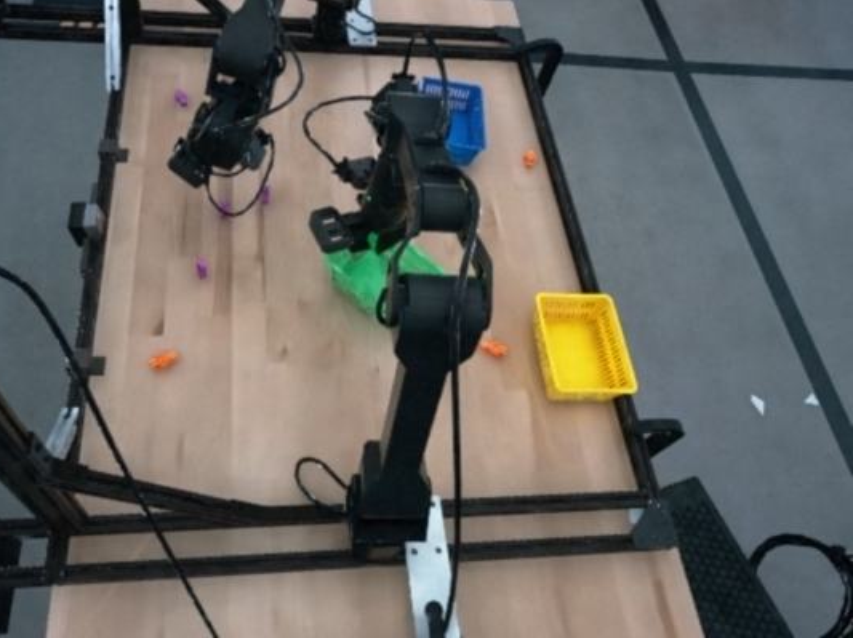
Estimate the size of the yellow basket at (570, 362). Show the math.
Actual size ≈ 15.4 cm
Edges: (571, 294), (594, 399)
Apparent size = √((594 − 571)² + (399 − 294)²) = 107 px
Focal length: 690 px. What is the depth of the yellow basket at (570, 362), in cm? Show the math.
Distance = focal length × actual size / apparent size = 690 × 15.4 / 107 = 99.3 cm
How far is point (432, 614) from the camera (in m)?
0.773
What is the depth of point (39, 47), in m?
2.397
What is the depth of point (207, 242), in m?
1.045
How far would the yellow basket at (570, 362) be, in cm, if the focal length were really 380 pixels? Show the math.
Distance = focal length × actual size / apparent size = 380 × 15.4 / 107 = 54.7 cm
